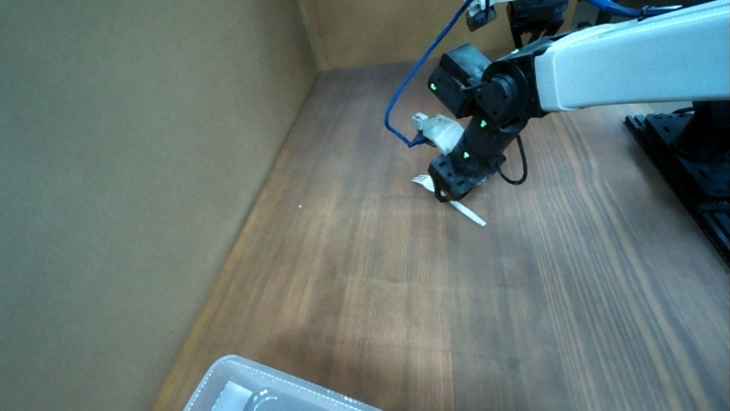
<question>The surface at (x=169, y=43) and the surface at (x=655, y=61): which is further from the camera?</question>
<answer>the surface at (x=169, y=43)</answer>
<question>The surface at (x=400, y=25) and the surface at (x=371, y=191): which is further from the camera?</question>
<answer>the surface at (x=400, y=25)</answer>
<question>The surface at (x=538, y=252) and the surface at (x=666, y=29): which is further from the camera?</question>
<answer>the surface at (x=538, y=252)</answer>
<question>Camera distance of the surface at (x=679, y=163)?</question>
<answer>47cm</answer>
